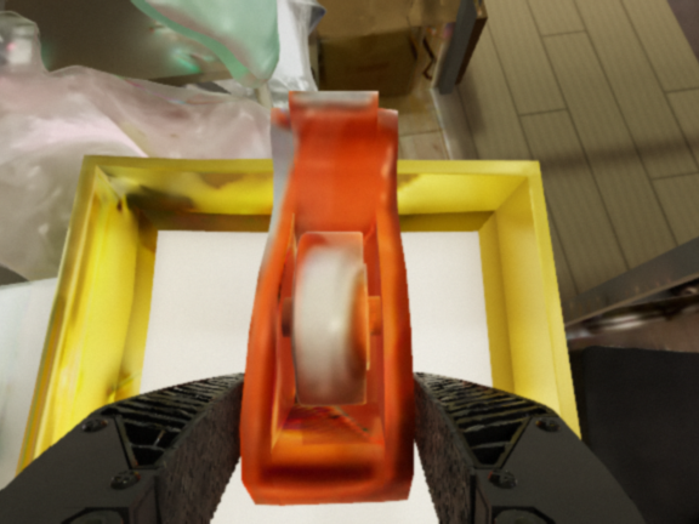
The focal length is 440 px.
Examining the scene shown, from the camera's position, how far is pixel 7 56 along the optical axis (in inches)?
20.85

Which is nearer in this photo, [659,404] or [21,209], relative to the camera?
[21,209]

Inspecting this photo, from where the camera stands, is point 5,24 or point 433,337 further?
point 5,24

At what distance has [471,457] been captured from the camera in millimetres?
82

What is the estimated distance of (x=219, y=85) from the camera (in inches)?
30.57

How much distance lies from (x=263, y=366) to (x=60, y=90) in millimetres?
520

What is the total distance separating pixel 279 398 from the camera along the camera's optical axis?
131 millimetres

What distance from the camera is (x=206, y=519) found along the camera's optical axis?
100 millimetres

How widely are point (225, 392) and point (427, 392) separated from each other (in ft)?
0.172

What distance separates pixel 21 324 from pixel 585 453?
329mm

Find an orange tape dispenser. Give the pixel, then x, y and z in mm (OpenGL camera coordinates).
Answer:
(299, 357), at (-13, -25, -115)

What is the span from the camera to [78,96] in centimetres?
48.4

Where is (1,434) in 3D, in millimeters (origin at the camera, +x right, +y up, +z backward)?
(-209, -104, -267)

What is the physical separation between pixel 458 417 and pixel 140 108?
59.7 centimetres

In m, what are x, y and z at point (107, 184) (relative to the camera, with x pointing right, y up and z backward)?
(-0.143, 0.045, -0.262)

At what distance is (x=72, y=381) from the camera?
0.225 metres

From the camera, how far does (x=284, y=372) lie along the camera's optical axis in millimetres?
140

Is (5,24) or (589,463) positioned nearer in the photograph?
(589,463)
